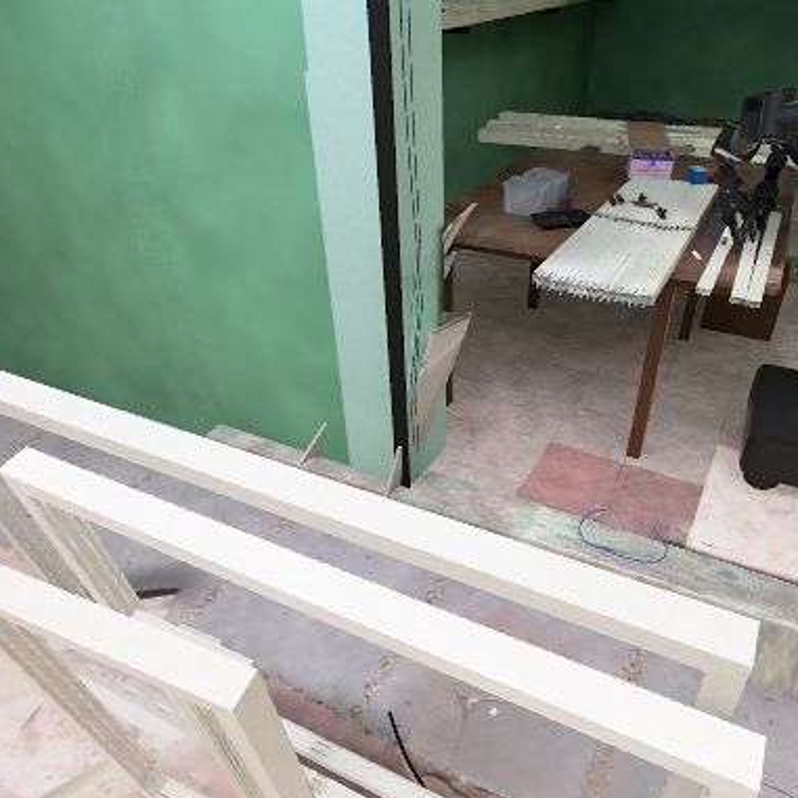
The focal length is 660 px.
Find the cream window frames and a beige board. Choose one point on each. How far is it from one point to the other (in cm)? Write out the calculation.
Cream window frames: at (631, 725), depth: about 76.9 cm
Beige board: at (430, 375), depth: about 227.9 cm
Gap in the image plane: about 57.0 cm
Depth gap = 227.9 - 76.9 = 151.0 cm
Total distance = sqrt(gap in the image plane^2 + depth gap^2) = sqrt(57.0^2 + 151.0^2) = 161.4 cm
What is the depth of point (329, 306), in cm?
214.3
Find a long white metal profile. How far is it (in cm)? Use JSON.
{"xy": [662, 275], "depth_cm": 194.9}
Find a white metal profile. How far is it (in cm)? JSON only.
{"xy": [759, 279], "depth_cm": 197.4}
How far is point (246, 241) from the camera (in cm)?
215.9
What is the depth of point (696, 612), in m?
0.78
